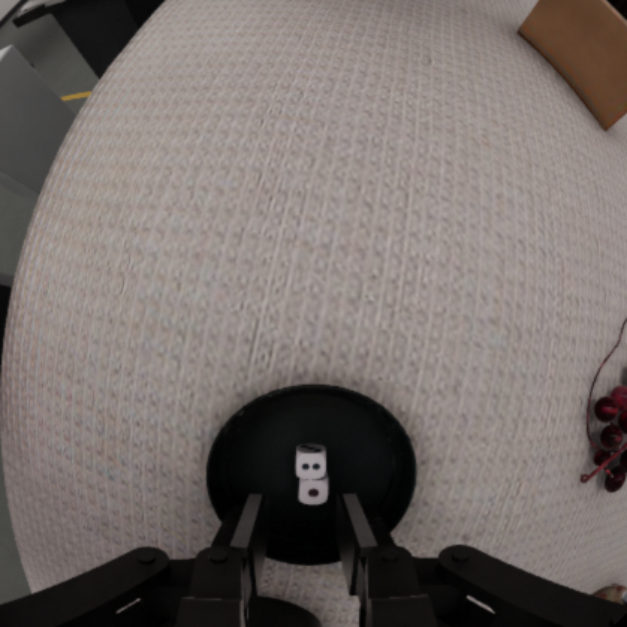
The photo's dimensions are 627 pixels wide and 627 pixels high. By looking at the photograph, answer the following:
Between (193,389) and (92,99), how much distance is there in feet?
0.667

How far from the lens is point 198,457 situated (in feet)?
0.396

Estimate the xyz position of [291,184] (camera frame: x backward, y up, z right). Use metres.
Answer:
(-0.133, 0.059, -0.010)

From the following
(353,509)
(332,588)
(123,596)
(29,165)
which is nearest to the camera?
(123,596)

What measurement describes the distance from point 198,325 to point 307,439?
0.066 m

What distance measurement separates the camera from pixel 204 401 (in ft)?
0.404

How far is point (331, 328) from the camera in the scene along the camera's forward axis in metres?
0.128

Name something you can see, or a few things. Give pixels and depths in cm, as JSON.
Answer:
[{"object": "small white die", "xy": [307, 488], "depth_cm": 10.7}]

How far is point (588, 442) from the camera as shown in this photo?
128 millimetres

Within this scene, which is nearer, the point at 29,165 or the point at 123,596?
the point at 123,596

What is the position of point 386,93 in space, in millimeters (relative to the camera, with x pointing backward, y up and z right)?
(-140, 123, 43)

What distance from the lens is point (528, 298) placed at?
133 mm

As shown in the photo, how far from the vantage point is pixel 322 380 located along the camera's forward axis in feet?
0.413

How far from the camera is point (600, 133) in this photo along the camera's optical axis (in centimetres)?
15.0

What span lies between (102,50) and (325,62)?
0.420 m

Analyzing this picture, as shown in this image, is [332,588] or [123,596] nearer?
[123,596]

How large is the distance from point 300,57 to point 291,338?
16.4 cm

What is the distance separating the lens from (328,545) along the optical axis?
4.37 inches
